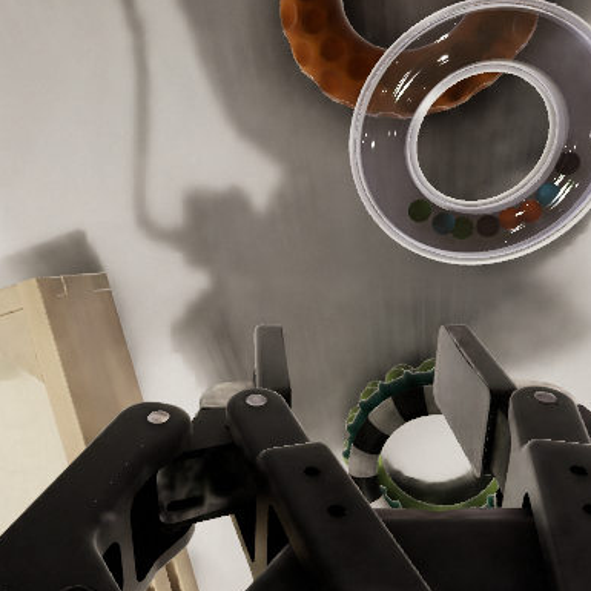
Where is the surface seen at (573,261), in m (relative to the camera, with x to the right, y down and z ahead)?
(0.095, -0.012, 0.240)

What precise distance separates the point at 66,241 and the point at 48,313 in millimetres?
63

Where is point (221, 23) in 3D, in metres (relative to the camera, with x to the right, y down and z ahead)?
(-0.030, -0.106, 0.256)

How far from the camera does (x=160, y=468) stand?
11.3cm

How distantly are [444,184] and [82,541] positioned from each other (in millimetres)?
192

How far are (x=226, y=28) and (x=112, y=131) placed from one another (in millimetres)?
61

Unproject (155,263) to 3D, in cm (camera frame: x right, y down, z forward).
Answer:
(-5.8, -1.3, 26.8)

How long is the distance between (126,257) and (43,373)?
68 mm

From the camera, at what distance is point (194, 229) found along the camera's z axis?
0.264 metres

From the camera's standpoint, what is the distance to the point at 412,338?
25.1 cm

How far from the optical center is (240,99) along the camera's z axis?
0.257m

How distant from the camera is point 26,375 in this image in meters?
0.280

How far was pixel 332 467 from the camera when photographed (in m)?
0.100

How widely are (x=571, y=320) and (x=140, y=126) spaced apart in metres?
0.179

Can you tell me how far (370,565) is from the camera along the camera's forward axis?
8.2 cm

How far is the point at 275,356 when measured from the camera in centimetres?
15.0

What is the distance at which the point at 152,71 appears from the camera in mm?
262
